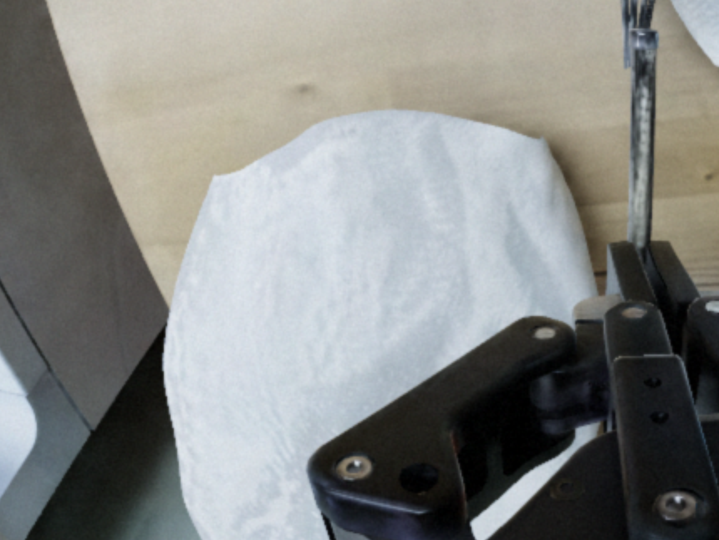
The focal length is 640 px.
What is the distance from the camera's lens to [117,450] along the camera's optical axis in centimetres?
67.3

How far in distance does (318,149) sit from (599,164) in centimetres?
10.9

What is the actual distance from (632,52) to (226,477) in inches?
7.79

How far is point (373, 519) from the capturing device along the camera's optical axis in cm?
8.6

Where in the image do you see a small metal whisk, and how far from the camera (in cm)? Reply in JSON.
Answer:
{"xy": [634, 54], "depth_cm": 13.2}

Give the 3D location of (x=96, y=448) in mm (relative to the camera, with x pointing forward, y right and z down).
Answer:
(686, -311, 208)

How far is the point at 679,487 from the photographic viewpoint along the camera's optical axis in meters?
0.070

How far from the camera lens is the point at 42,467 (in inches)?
18.70

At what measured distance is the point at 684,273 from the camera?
5.27 inches

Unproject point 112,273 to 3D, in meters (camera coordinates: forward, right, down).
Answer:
(0.584, -0.237, 0.009)

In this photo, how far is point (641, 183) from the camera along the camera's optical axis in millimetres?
143

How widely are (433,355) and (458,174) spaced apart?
0.059 m

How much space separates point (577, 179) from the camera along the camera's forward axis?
0.776 ft

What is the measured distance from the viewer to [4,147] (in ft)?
1.519

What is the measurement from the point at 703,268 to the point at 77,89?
0.989 feet
